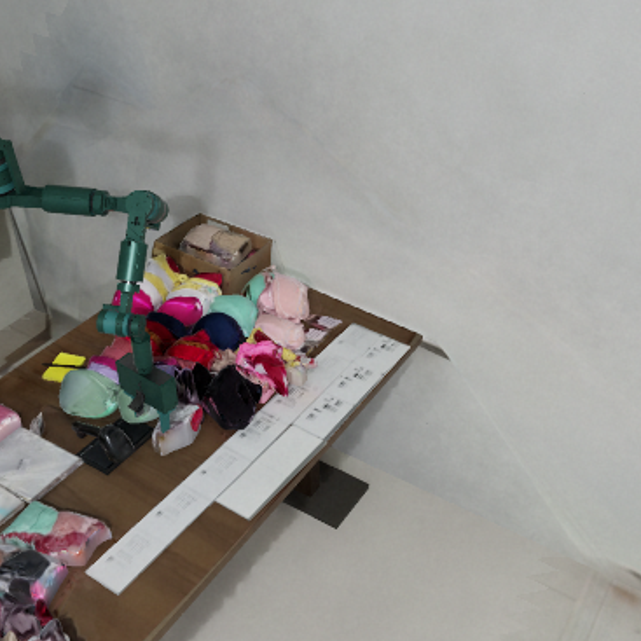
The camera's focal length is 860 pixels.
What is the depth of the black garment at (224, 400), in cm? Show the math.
Physical size: about 16.3 cm
Edges: (222, 427), (228, 365)
Size in the image = sqrt((228 - 222)^2 + (427 - 365)^2) = 62 px
Depth = focal length * physical size / size in the image = 860 * 16.3 / 62 = 226.1 cm
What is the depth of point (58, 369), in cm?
238.3
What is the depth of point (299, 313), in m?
2.61
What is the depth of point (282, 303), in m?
2.59
